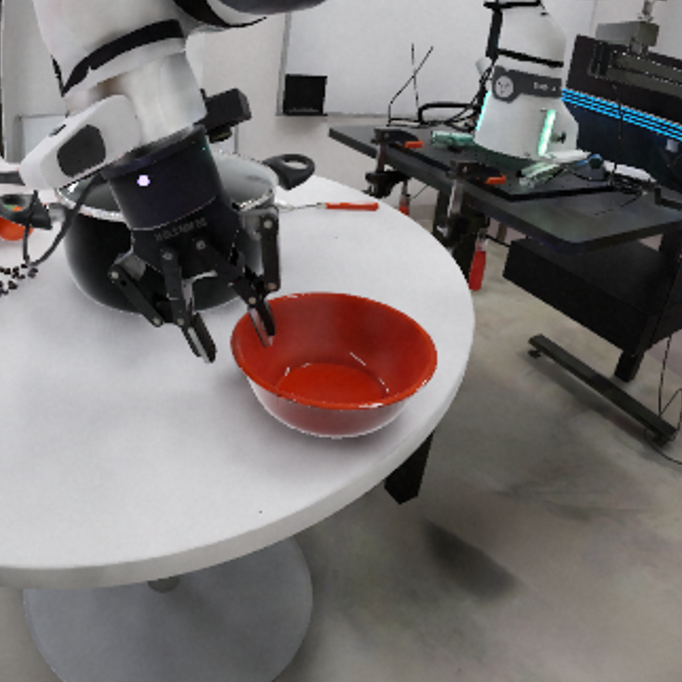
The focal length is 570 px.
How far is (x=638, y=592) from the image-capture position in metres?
1.105

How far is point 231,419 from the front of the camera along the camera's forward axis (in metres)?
0.446

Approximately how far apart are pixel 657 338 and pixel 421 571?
0.782 meters

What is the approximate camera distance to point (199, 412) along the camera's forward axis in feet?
1.470

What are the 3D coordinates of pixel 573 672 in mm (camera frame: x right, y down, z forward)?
(434, 675, 947)

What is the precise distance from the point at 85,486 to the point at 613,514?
1329 millimetres

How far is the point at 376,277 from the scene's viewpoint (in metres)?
0.678

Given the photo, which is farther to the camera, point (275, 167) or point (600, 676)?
point (600, 676)

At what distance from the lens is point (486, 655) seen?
3.251 ft

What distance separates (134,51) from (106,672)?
1008 mm

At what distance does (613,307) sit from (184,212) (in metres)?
1.129

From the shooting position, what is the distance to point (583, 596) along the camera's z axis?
3.627 feet

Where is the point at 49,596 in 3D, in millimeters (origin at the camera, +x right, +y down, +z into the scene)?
(-584, 518, 974)

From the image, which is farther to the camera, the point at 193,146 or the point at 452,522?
the point at 452,522

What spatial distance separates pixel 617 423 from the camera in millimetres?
1631

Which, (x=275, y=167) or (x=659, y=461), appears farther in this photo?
(x=659, y=461)

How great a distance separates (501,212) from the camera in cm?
74.4
